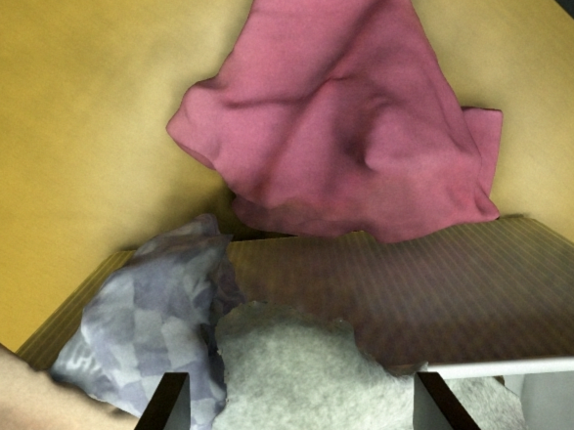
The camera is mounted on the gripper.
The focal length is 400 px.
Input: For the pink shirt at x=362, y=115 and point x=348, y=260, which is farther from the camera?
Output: Point x=348, y=260.
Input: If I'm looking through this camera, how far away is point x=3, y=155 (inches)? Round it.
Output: 12 inches.
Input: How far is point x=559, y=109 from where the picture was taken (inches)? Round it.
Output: 11 inches.
